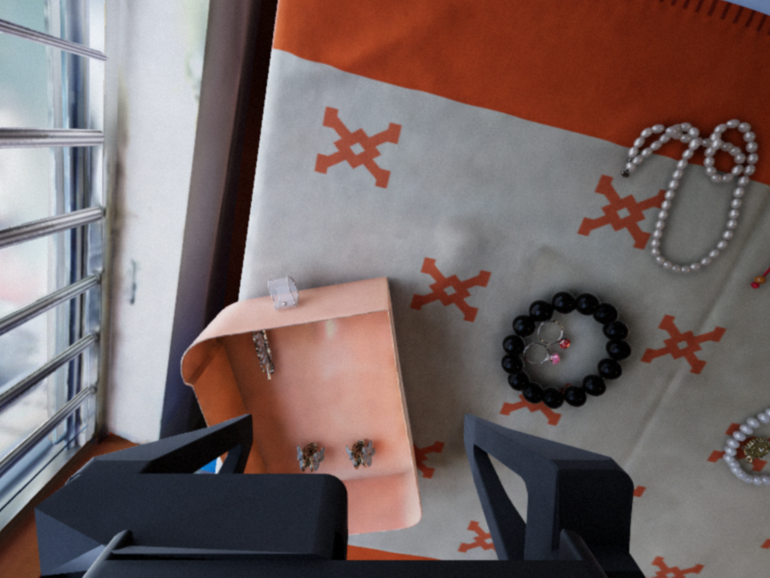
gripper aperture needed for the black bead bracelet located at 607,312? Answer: 8.7 centimetres
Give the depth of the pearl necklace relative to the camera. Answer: 21.7 centimetres
